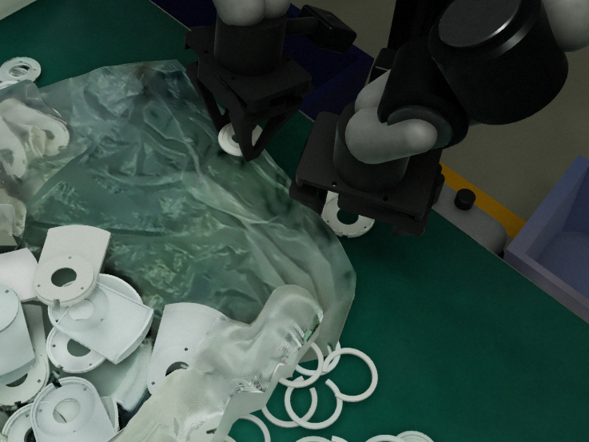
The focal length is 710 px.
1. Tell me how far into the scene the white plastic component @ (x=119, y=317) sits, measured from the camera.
Along the camera's viewing axis, the white plastic component @ (x=119, y=317) is 24.1 inches out.
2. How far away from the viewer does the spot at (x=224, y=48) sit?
The spot at (x=224, y=48) has a depth from the camera of 22.5 inches.
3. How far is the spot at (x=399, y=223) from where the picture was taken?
The distance from the camera to the spot at (x=399, y=223) is 21.6 inches.
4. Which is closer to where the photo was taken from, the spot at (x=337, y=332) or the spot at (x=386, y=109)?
Checking the spot at (x=337, y=332) against the spot at (x=386, y=109), the one with less depth is the spot at (x=386, y=109).
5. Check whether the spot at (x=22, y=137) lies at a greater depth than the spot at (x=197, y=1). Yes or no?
no
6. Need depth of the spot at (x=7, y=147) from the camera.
The distance between the camera and the spot at (x=7, y=147) comes out to 27.0 inches.
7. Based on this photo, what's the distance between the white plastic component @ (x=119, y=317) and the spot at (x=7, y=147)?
The real-world distance between the white plastic component @ (x=119, y=317) and the spot at (x=7, y=147) is approximately 8.4 inches.
